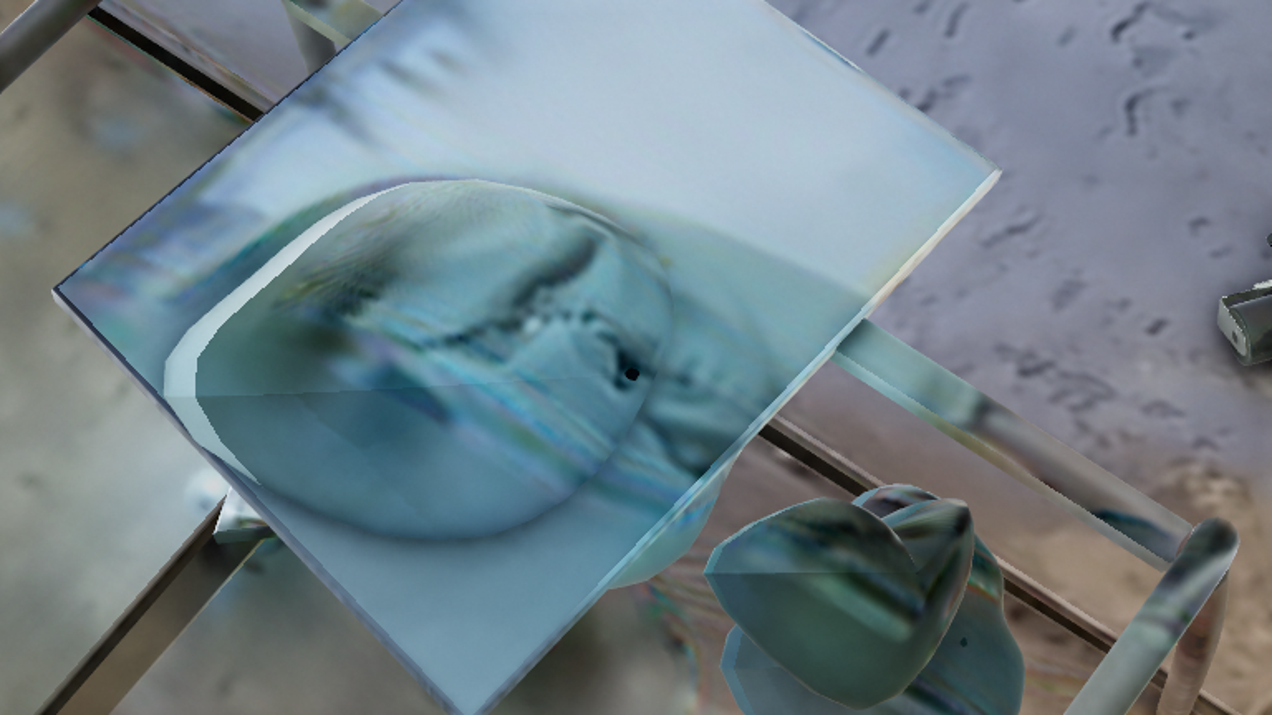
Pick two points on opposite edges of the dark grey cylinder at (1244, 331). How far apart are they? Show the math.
True size ≈ 4.3 cm
Edge pixels: (1244, 291), (1244, 365)
Apparent size = 365 - 291 = 74 px
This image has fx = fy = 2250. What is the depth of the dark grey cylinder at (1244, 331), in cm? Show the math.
Depth = focal length * true size / apparent size = 2250 * 4.3 / 74 = 130.7 cm
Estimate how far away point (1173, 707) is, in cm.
110.7
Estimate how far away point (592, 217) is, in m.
0.87
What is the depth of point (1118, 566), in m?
1.22
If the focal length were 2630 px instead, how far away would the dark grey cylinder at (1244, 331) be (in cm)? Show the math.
Depth = focal length * true size / apparent size = 2630 * 4.3 / 74 = 152.8 cm
